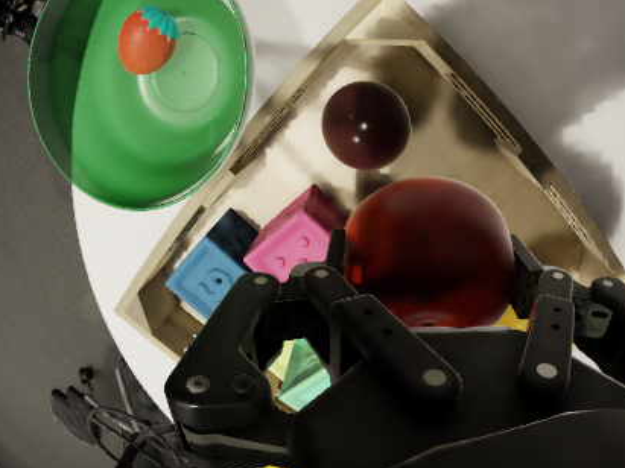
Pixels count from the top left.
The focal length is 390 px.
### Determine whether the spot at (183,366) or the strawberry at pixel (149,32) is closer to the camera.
spot at (183,366)

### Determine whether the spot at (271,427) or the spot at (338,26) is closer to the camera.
spot at (271,427)

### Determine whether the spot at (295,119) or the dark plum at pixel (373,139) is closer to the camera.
dark plum at pixel (373,139)

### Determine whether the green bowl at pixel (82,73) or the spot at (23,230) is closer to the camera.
green bowl at pixel (82,73)

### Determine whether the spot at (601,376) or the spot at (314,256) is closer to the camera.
spot at (601,376)

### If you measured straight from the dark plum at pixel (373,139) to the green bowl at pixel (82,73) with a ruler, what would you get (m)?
0.204

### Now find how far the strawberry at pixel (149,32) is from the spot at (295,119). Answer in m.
0.114

